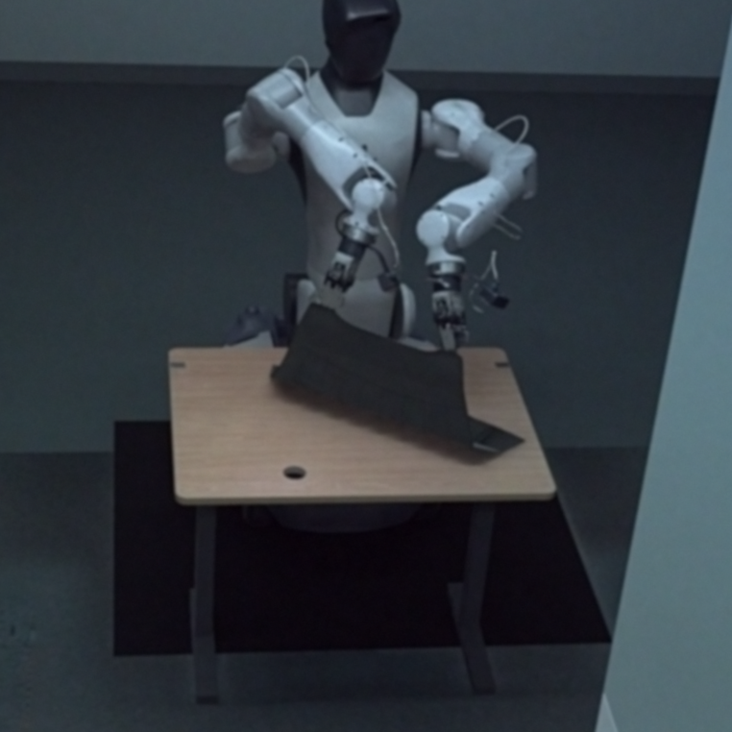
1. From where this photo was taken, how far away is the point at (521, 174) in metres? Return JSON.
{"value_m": 3.66}
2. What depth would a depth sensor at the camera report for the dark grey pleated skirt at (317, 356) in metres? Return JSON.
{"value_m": 3.65}
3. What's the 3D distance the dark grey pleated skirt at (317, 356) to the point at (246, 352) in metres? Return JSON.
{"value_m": 0.34}
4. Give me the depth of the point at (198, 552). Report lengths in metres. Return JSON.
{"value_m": 3.83}
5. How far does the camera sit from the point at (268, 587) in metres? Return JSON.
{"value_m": 4.17}
